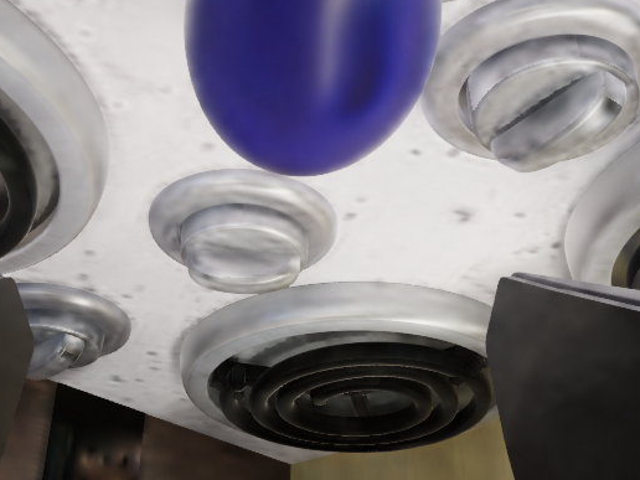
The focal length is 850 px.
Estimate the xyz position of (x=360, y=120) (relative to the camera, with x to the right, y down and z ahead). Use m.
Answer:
(0.006, -0.017, 0.122)

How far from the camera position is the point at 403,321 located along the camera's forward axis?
0.908 ft

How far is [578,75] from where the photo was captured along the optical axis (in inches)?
7.05

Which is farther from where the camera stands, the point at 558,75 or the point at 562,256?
the point at 562,256

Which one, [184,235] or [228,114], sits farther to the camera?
[184,235]

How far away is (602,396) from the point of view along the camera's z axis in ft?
0.209

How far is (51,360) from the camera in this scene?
28.6cm

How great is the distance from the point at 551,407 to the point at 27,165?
0.517 feet

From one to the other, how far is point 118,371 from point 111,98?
168mm

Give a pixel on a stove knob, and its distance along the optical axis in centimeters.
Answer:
(530, 99), 18.6 centimeters

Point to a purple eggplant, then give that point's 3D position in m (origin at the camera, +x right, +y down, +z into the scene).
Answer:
(283,37), at (-0.005, -0.026, 0.110)

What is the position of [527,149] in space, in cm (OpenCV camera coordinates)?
(4.5, -2.0, 18.8)

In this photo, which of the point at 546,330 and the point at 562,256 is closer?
the point at 546,330

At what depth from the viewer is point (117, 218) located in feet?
0.814

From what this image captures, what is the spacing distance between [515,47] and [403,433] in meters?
0.208

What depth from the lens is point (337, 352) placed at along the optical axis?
0.949ft

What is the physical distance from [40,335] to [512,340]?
0.761ft

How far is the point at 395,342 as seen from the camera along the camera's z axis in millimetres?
290

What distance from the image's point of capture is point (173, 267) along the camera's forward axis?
0.272 metres
